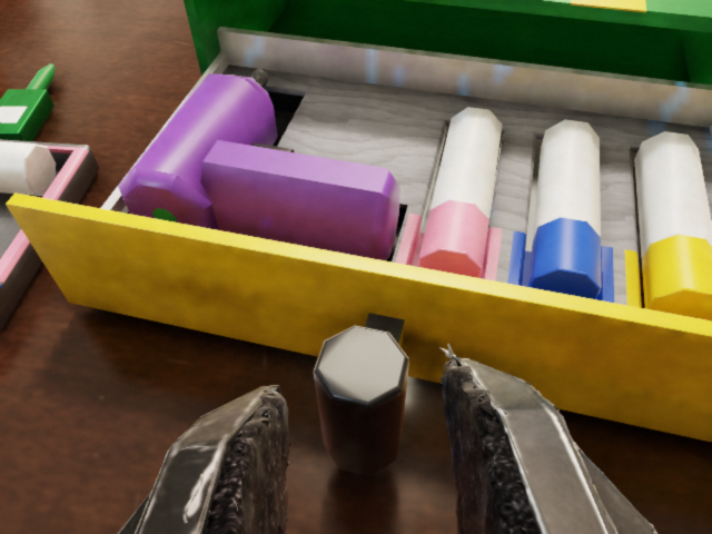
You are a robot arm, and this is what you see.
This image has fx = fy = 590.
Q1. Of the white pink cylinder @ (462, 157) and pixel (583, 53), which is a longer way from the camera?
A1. Pixel (583, 53)

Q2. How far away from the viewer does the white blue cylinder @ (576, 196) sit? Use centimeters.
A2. 15.7 centimeters

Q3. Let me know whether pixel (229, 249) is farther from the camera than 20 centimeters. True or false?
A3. False

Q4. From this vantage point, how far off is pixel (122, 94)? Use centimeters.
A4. 23.8 centimeters

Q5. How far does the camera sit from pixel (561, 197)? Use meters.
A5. 0.156 meters

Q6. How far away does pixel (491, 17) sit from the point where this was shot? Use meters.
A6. 0.262 meters

